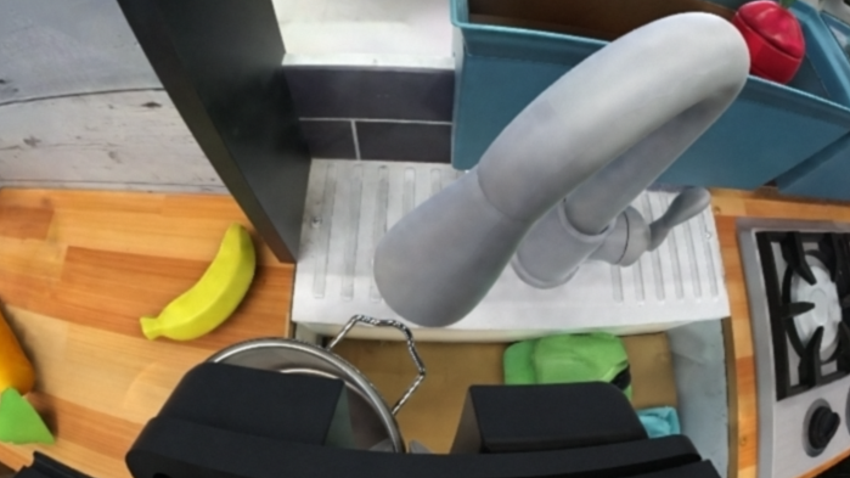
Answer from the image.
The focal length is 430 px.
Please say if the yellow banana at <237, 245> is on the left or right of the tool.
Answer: I'm going with left.
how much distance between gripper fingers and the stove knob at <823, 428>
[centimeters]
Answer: 34.9 cm from the fingertips.
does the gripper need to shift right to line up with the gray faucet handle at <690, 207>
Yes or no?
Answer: yes
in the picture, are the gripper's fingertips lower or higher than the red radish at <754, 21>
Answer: The gripper's fingertips are lower in the picture.
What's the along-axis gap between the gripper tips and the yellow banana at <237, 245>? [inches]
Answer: I'd say 4.7 in.
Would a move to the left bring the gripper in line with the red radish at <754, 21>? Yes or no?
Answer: no
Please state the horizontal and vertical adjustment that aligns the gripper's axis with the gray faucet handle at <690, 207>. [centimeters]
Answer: You'd move 14.4 cm right and 7.0 cm up.
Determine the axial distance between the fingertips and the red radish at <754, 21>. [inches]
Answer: About 3.1 in.
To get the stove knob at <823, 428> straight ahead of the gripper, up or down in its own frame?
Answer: You'd move down.
